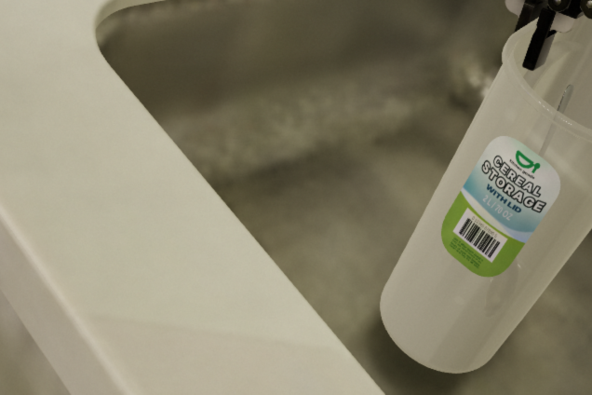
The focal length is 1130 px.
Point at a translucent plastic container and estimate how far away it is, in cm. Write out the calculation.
Position in the image: (484, 259)
Edge pixels: (465, 134), (588, 233)
Span in the image = sqrt((588 - 465)^2 + (233 - 134)^2) = 158 px
Actual span: about 8.6 cm
Depth = focal length * actual span / span in the image = 1130 * 8.6 / 158 = 61.5 cm
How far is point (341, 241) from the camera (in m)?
0.756
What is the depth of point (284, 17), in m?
0.737
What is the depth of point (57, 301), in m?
0.458
